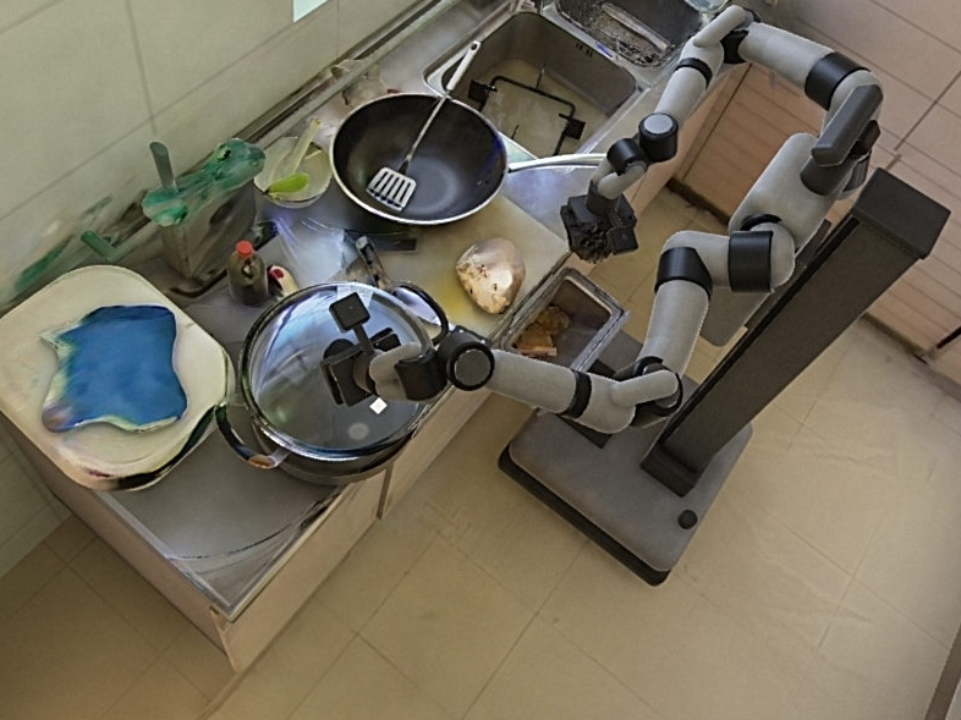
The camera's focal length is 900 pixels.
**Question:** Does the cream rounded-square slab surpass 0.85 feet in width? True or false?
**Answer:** true

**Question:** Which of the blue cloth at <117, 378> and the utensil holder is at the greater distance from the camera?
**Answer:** The utensil holder is further away.

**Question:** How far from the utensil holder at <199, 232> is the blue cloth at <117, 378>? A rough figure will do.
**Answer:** About 1 foot, straight-line.

